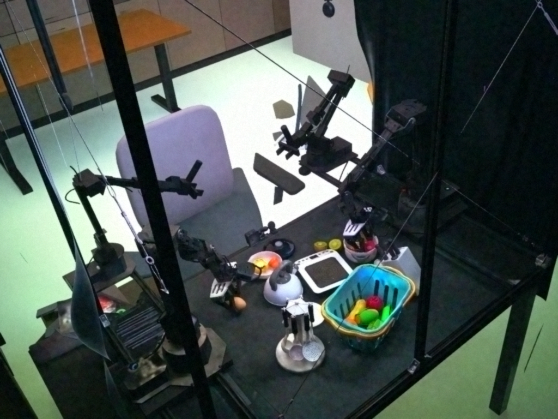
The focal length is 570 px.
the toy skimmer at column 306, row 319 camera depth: 4.9ft.
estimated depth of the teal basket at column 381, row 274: 5.6ft.
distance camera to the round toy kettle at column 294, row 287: 5.8ft.
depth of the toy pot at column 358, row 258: 6.1ft.
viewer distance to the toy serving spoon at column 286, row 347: 5.3ft.
